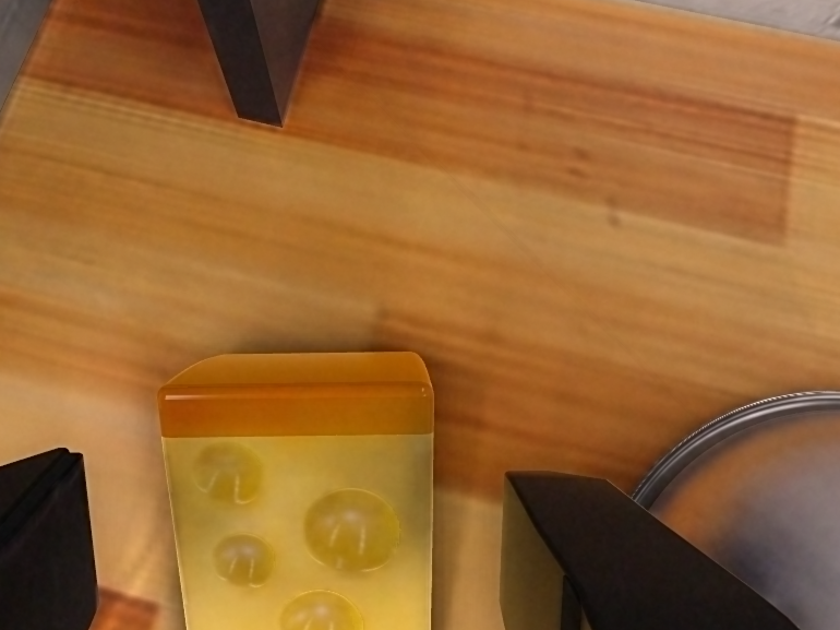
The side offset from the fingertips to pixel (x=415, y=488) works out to 1.5 cm right.
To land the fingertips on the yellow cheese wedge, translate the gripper 0.5 cm right, 0.9 cm down and 0.9 cm forward.
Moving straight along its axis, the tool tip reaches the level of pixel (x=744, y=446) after 2.3 cm.
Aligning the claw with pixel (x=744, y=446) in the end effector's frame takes 7.0 cm right and 0.2 cm up.
